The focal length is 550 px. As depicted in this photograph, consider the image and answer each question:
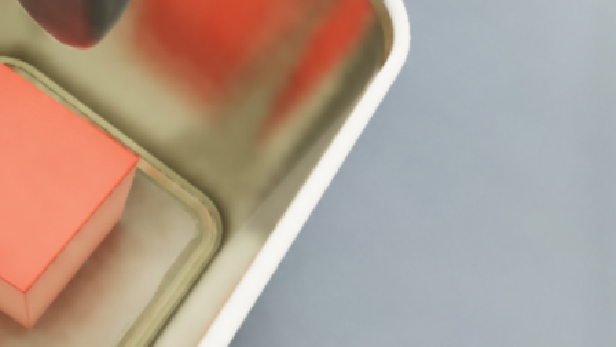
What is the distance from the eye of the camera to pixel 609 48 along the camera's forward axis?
0.24 m

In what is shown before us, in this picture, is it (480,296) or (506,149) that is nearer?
(480,296)

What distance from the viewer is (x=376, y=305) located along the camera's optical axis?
0.14 meters

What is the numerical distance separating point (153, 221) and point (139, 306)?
20mm

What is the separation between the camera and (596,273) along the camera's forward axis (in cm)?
18.0

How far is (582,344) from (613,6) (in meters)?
0.17

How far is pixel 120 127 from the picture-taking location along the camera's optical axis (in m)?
0.13

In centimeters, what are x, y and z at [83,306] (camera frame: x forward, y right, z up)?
(10.8, -4.6, -2.7)

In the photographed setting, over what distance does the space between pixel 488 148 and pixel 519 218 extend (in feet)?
0.08

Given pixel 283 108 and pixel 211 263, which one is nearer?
pixel 283 108

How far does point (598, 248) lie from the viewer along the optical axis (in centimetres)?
18.6

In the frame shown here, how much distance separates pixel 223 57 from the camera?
0.10 metres

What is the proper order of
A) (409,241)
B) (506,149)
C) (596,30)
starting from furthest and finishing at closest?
(596,30), (506,149), (409,241)

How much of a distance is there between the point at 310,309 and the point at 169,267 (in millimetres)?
37

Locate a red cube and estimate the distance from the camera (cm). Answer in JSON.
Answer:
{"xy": [25, 179], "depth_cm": 8.6}

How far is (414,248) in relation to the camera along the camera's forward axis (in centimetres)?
15.5

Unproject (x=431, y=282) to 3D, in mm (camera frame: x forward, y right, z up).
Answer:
(152, 33, -30)

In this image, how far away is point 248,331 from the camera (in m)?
0.12
